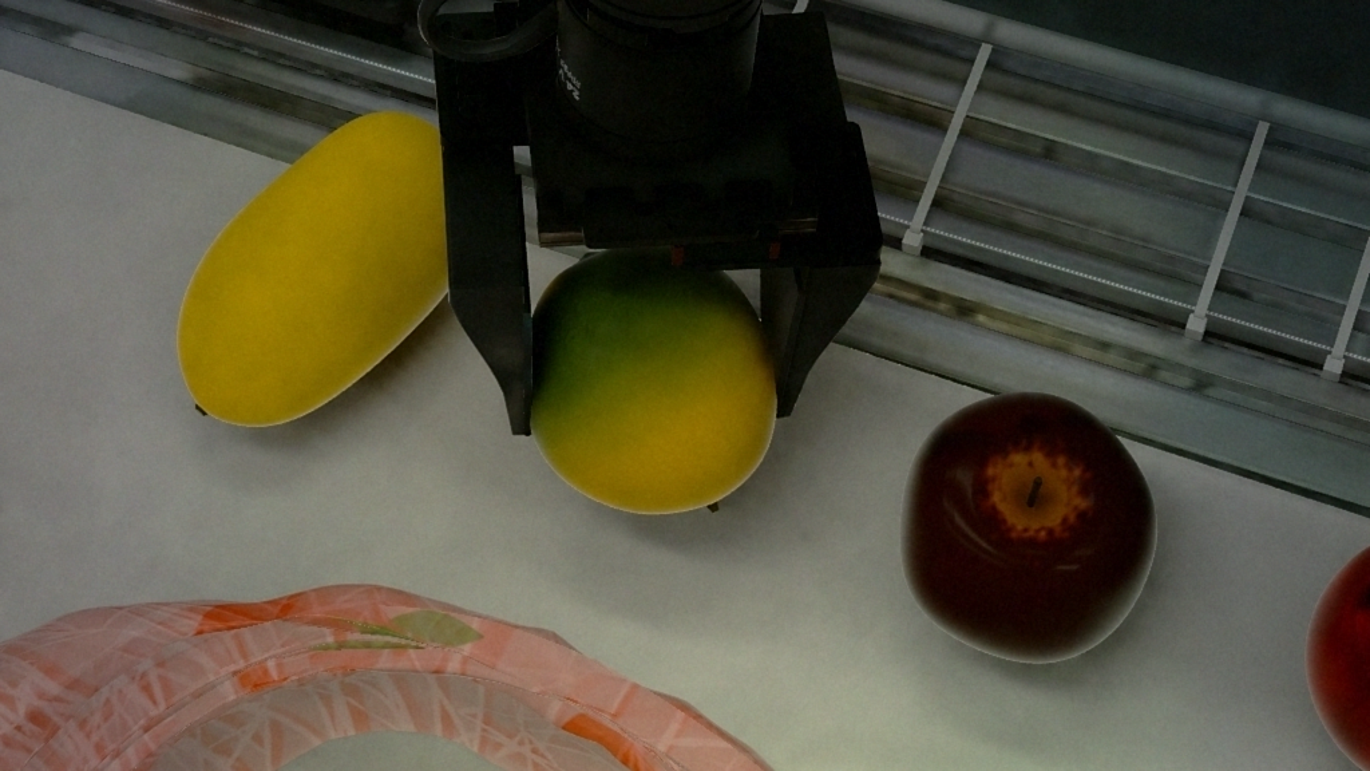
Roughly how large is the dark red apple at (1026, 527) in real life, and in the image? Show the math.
Actual size ≈ 7.9 cm
Edges: (984, 653), (1069, 400)
Size in the image = sqrt((1069 - 984)^2 + (653 - 400)^2) = 267 px
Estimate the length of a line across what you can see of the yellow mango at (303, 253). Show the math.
Actual size ≈ 6.7 cm
Edges: (254, 196), (388, 353)
Size in the image = sqrt((388 - 254)^2 + (353 - 196)^2) = 206 px
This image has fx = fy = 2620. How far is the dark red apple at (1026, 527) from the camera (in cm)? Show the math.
Depth = focal length * actual size / size in the image = 2620 * 7.9 / 267 = 77.5 cm
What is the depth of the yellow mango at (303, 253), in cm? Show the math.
Depth = focal length * actual size / size in the image = 2620 * 6.7 / 206 = 85.2 cm
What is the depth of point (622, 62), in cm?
71.4
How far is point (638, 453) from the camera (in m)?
0.78
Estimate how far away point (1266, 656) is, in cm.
82.1
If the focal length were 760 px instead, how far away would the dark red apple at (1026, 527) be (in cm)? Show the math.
Depth = focal length * actual size / size in the image = 760 * 7.9 / 267 = 22.5 cm
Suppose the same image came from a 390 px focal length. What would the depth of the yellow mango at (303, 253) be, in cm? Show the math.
Depth = focal length * actual size / size in the image = 390 * 6.7 / 206 = 12.7 cm
